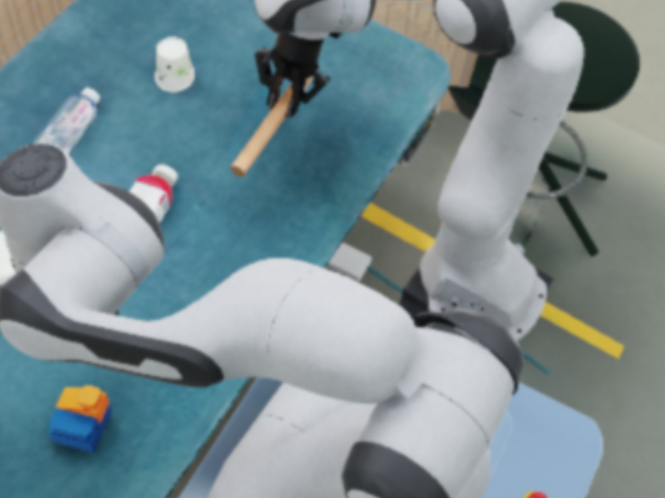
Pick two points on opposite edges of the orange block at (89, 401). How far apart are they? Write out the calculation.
Real size ≈ 6.8 cm
Opposite edges: (63, 392), (106, 408)
Size in the image = √((106 - 63)² + (408 - 392)²) = 46 px
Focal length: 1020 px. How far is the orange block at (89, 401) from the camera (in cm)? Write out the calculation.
Depth = focal length × real size / size in the image = 1020 × 6.8 / 46 = 150.8 cm
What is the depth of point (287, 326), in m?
0.897
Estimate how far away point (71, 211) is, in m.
1.016
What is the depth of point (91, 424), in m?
1.468
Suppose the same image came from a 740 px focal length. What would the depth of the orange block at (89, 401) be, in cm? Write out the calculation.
Depth = focal length × real size / size in the image = 740 × 6.8 / 46 = 109.4 cm
